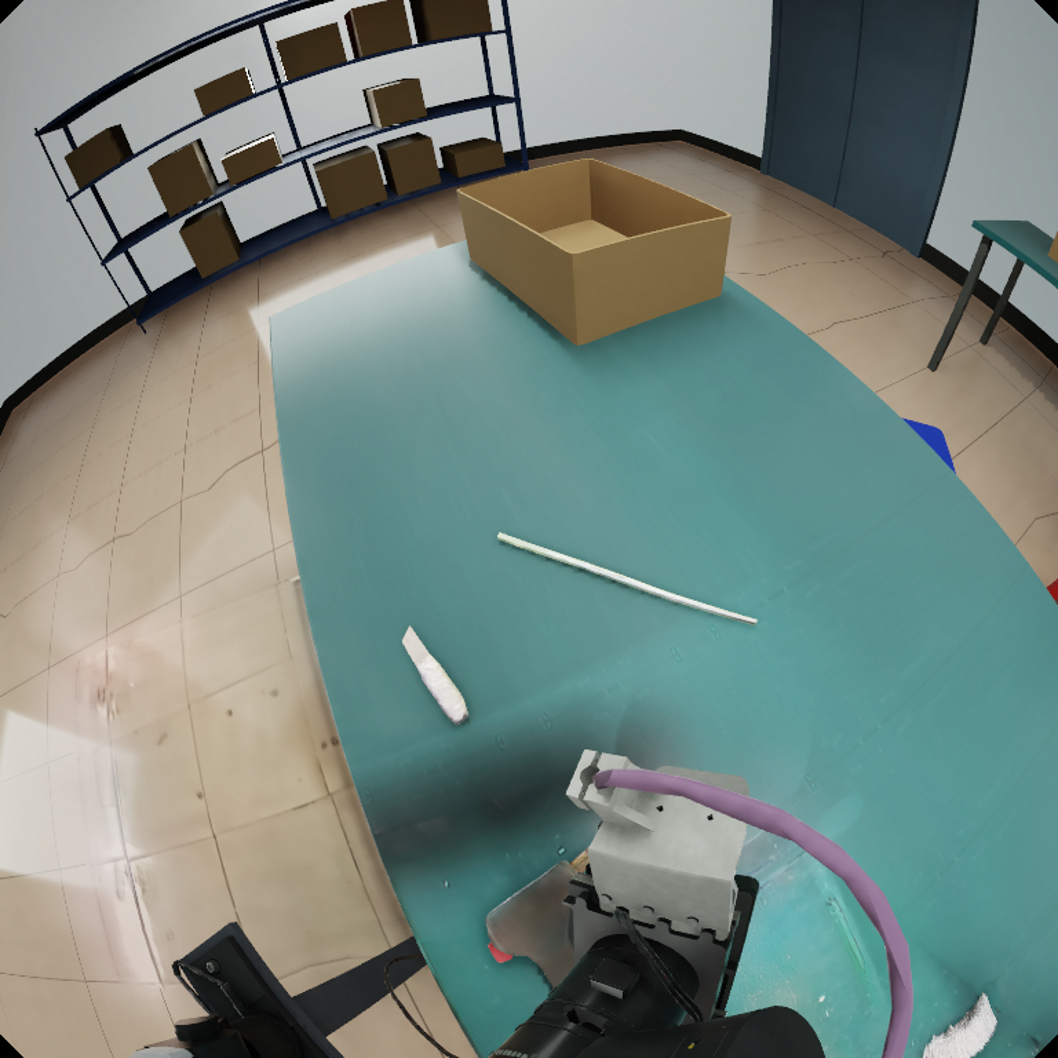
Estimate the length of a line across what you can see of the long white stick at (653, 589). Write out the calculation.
Real size ≈ 27.2 cm
Edge pixels: (497, 536), (756, 624)
Size in pixels = √((756 - 497)² + (624 - 536)²) = 274 px
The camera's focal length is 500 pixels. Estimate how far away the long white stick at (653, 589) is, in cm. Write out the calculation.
Depth = focal length · real size / size in pixels = 500 · 27.2 / 274 = 49.6 cm
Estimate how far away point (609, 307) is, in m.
0.665
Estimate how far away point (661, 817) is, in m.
0.164
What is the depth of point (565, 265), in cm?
59.6
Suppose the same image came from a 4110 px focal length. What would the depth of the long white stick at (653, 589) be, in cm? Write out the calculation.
Depth = focal length · real size / size in pixels = 4110 · 27.2 / 274 = 408.0 cm
